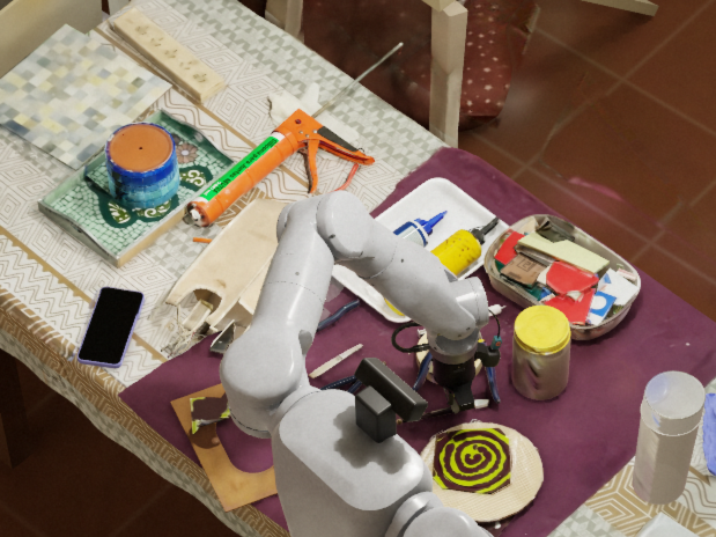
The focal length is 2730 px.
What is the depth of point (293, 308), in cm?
383.5
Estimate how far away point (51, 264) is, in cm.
460.1
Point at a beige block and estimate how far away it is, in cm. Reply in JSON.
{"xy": [186, 72], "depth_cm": 485.2}
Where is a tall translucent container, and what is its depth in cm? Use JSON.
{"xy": [655, 449], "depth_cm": 417.7}
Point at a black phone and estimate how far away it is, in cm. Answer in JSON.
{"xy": [116, 325], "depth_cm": 450.3}
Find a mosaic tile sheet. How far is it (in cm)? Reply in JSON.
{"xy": [71, 66], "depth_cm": 488.4}
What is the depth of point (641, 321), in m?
4.522
